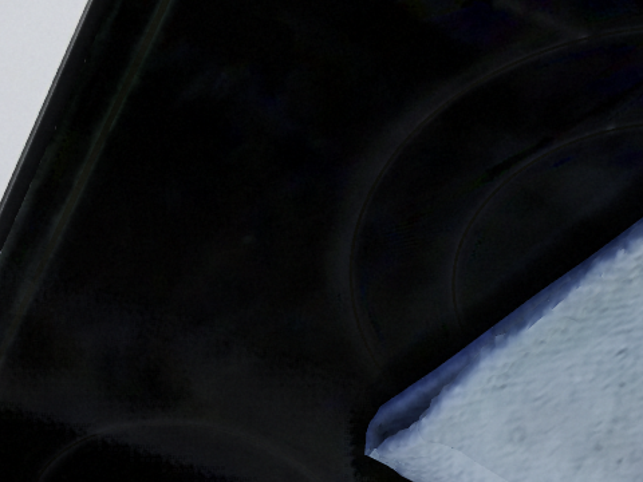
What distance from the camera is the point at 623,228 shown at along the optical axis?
1.848 feet

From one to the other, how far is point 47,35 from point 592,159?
195mm

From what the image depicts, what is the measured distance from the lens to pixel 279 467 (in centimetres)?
66.4

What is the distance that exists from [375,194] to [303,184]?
27 mm

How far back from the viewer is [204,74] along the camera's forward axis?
21.05 inches

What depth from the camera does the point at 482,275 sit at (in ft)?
1.914

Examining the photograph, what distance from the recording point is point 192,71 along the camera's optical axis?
53.4 centimetres

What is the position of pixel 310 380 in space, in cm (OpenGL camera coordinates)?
(-0.5, -5.7, -62.8)

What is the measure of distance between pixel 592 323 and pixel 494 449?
0.236 feet

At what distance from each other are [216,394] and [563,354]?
14.6 cm

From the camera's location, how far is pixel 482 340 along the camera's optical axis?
1.962ft

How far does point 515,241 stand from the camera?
22.51 inches

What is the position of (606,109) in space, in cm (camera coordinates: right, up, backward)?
(9.7, 4.5, -53.1)

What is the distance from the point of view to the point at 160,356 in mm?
627

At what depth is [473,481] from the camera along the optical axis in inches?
24.32

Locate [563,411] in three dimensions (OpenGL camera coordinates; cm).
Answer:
(9.3, -6.6, -60.1)
